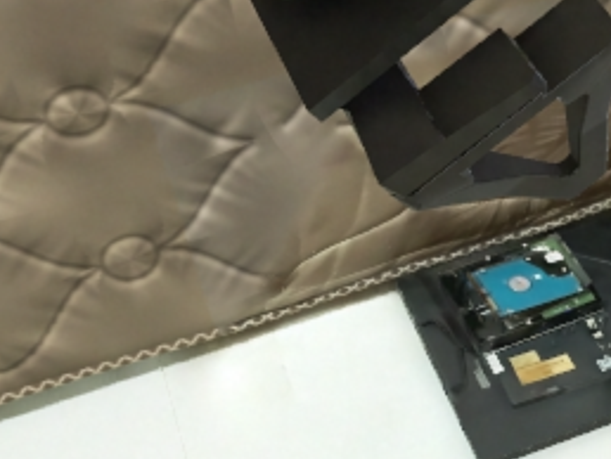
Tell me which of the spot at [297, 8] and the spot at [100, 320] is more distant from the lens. The spot at [100, 320].
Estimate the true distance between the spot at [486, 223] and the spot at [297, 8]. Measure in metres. 1.1 metres.
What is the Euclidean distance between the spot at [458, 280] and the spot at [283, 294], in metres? 0.2 metres.
